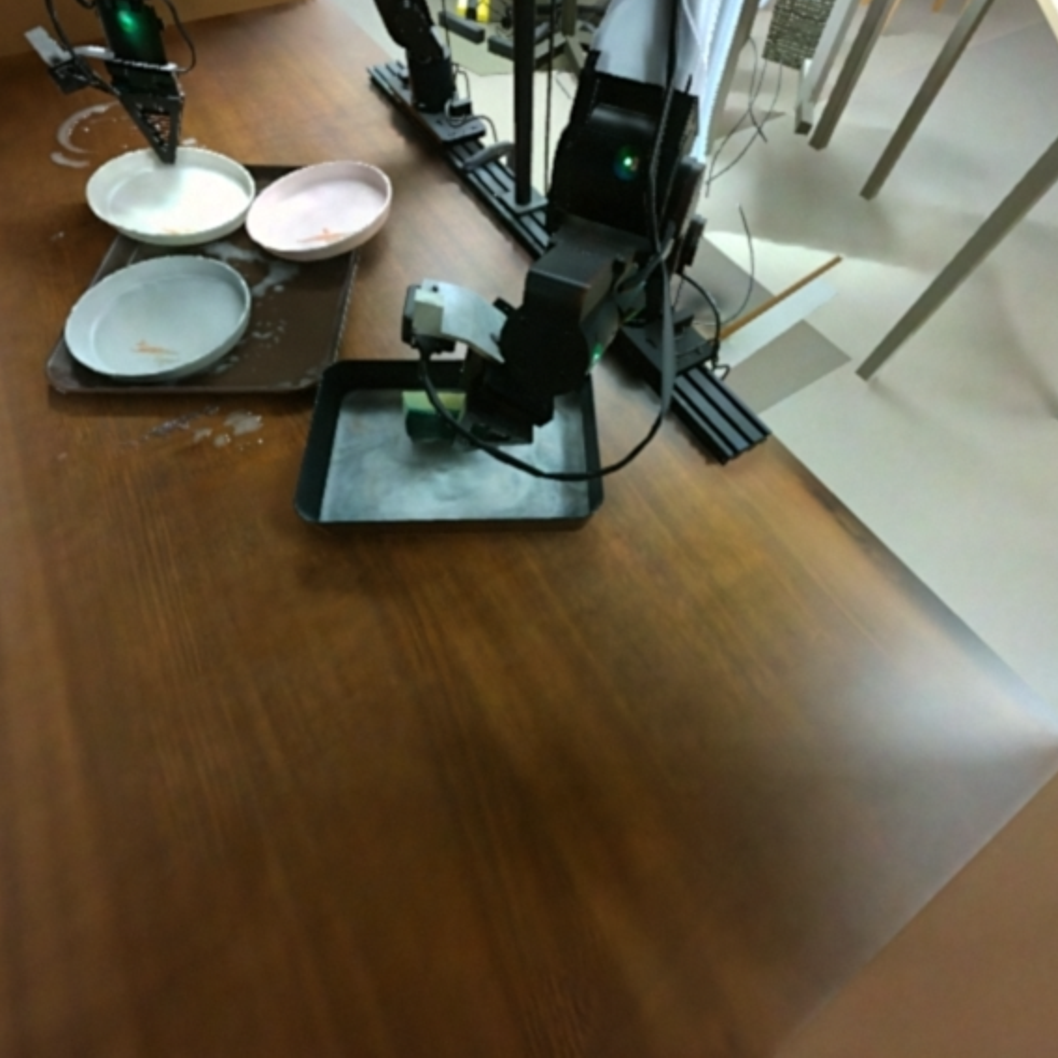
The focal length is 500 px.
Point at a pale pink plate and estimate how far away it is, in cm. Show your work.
Pixel: (323, 226)
Edge pixels: (251, 235), (389, 188)
Size in pixels = √((389 - 251)² + (235 - 188)²) = 146 px
Actual size ≈ 18.4 cm
Depth = focal length × actual size / size in pixels = 500 × 18.4 / 146 = 63.0 cm
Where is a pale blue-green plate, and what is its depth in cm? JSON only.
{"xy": [133, 308], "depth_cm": 57.2}
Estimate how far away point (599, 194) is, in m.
0.289
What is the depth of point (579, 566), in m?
0.453
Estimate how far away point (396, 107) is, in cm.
79.1
